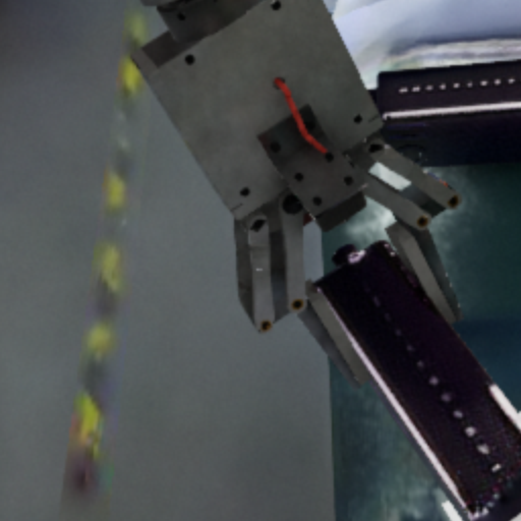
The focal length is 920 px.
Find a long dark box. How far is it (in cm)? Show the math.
Pixel: (414, 381)
Opposite edges: (390, 413), (473, 354)
Size in pixels = sqrt((473 - 390)^2 + (413 - 354)^2) = 102 px
Real size ≈ 5.2 cm
Depth = focal length * real size / size in pixels = 920 * 5.2 / 102 = 46.9 cm
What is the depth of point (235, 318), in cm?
157.8
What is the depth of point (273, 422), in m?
1.454
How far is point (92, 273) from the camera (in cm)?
170.2
